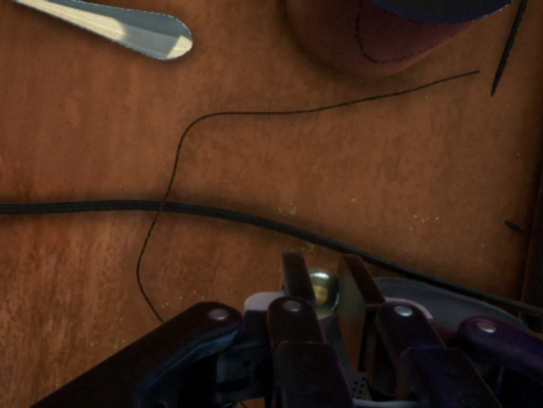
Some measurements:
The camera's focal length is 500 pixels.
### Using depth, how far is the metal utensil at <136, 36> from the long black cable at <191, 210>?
About 0.091 m.

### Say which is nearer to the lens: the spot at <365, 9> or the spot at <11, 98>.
The spot at <365, 9>.

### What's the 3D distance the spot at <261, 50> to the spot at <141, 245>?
About 0.118 m.

